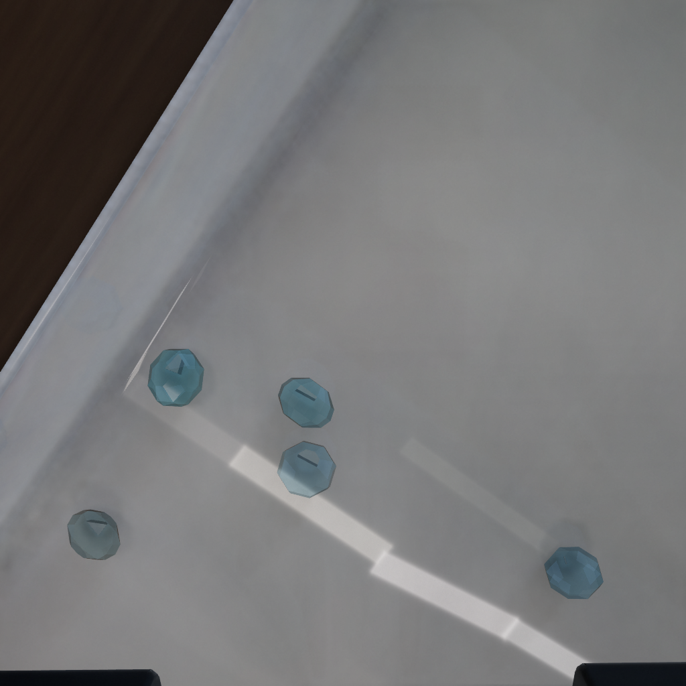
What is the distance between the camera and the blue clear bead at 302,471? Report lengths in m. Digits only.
0.132
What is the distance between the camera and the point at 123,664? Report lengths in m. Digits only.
0.155
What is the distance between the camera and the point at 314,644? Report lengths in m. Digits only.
0.153
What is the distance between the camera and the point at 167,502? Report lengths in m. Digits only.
0.144
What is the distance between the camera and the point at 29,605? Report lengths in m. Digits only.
0.151
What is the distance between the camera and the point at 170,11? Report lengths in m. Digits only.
0.119
